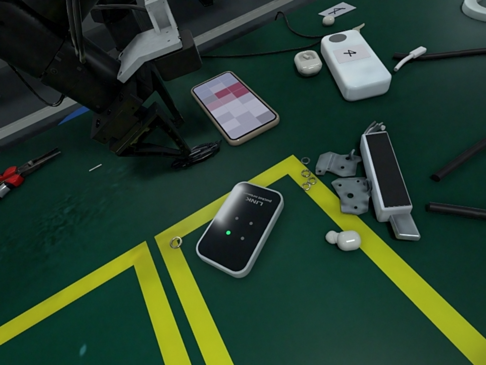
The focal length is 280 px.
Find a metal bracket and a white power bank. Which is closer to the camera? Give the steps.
Metal bracket: at (326, 163), depth ≈ 33.0 cm
White power bank: at (364, 72), depth ≈ 38.2 cm
Compare the depths: 33.0 < 38.2
Closer to the camera: metal bracket
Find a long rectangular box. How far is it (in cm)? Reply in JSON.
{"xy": [380, 169], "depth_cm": 28.7}
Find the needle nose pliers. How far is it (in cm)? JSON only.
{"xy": [14, 178], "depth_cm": 42.2}
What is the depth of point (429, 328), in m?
0.217
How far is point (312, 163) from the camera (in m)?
0.340
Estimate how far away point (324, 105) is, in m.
0.398
